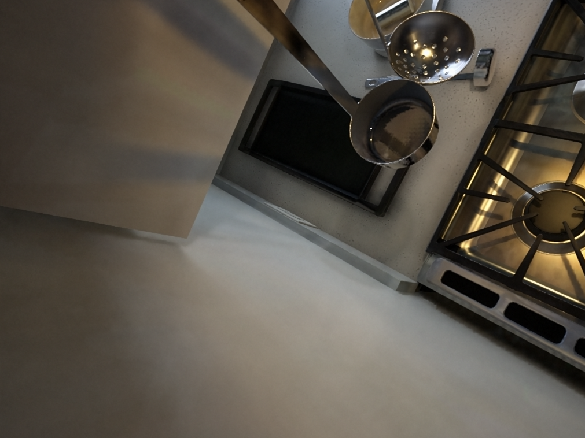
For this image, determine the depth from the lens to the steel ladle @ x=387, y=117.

About 339 millimeters.

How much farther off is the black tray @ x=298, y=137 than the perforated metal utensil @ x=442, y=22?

About 581 millimeters.

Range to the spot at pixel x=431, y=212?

About 673 millimeters.

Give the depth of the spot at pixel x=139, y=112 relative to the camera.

About 232 millimeters.

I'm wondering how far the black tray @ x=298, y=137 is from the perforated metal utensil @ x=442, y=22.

About 595 millimeters.

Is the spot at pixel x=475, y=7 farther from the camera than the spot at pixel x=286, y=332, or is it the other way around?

The spot at pixel x=475, y=7.

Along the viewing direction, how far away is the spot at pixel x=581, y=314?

About 479 millimeters.

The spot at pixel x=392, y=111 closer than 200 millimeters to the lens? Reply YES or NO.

NO.

